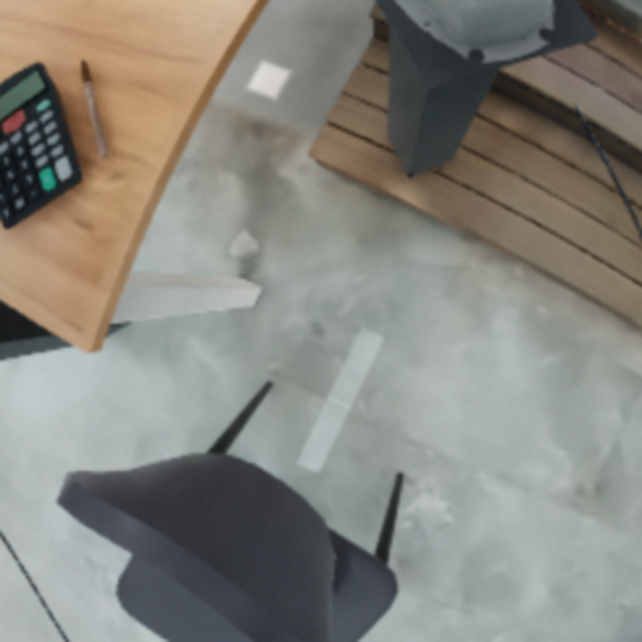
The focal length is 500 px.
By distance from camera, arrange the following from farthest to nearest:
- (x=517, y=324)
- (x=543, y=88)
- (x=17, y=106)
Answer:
(x=517, y=324) → (x=543, y=88) → (x=17, y=106)

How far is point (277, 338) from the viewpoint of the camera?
4.052 feet

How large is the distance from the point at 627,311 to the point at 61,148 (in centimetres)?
115.4

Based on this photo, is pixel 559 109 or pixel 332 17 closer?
pixel 559 109

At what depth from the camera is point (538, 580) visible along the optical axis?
1.184 metres

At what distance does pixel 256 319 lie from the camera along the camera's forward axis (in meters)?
1.239

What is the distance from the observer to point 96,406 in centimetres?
131.2

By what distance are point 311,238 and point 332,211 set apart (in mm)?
82

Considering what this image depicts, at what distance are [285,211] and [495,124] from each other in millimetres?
548

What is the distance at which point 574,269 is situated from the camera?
3.408 ft

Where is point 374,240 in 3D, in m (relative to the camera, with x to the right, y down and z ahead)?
(0.128, -0.194, 1.193)

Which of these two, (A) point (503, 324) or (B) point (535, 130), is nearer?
(B) point (535, 130)

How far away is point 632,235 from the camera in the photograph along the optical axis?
1.015 metres

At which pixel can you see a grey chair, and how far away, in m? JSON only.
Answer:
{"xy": [261, 627], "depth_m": 0.401}

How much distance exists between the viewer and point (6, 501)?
1384mm

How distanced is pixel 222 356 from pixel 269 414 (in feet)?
0.619

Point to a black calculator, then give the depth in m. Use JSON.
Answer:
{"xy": [35, 117], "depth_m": 0.451}

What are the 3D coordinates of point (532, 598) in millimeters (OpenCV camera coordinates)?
(589, 798, 1188)

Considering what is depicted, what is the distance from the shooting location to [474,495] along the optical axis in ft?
3.919
